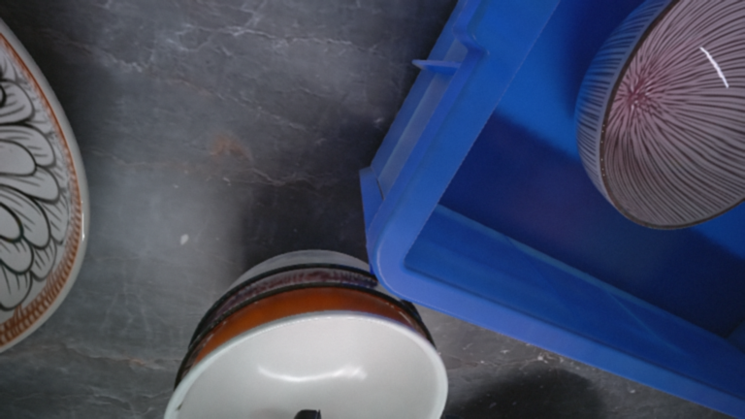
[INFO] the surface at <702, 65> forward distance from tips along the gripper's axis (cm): 15.6
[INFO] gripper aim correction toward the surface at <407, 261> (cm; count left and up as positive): (-0.8, 1.8)
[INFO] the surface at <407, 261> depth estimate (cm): 13.4
